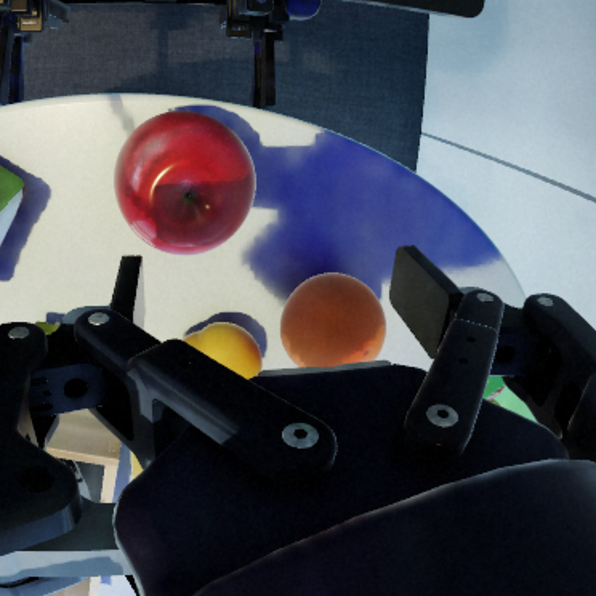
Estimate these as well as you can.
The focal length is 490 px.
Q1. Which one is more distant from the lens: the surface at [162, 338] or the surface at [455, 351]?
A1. surface at [162, 338]

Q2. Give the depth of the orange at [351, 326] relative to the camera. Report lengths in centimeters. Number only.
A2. 29.2

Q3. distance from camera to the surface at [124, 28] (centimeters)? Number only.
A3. 108.4

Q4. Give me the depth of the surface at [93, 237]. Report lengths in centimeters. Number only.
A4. 29.4

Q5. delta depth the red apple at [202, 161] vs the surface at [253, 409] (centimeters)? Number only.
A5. 13.8

